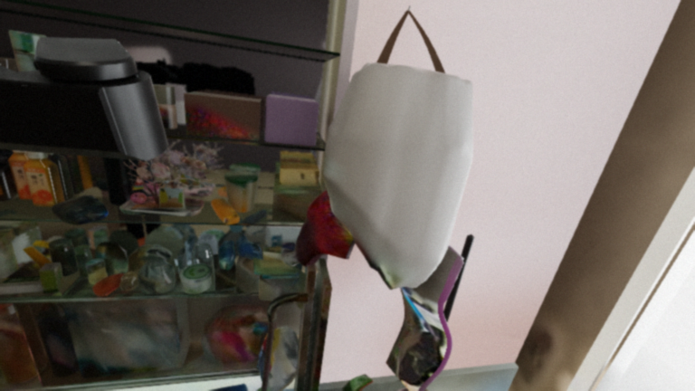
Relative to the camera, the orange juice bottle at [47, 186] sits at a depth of 822 mm.
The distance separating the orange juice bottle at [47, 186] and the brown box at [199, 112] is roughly 495 mm.
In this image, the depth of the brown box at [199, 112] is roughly 791 mm.
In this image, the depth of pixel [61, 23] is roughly 767 mm.
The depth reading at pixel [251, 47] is 875 mm.
